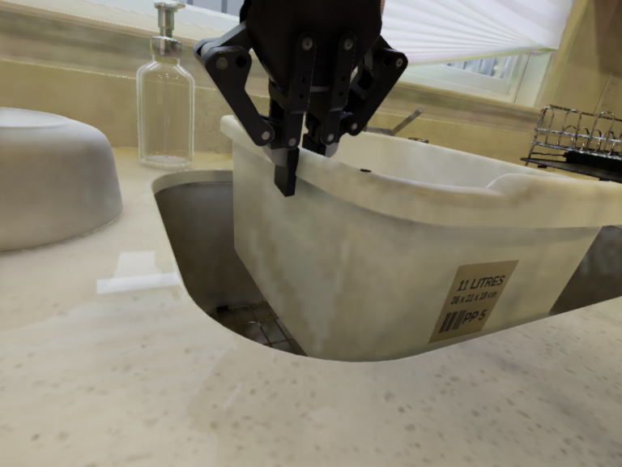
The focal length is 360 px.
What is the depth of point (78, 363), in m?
0.15
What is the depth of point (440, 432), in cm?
13.9
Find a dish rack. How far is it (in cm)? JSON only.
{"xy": [585, 164], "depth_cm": 78.2}
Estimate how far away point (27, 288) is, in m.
0.19
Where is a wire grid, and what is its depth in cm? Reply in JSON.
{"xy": [220, 310], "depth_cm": 56.1}
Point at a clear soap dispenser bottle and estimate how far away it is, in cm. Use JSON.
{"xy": [174, 95], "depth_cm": 43.0}
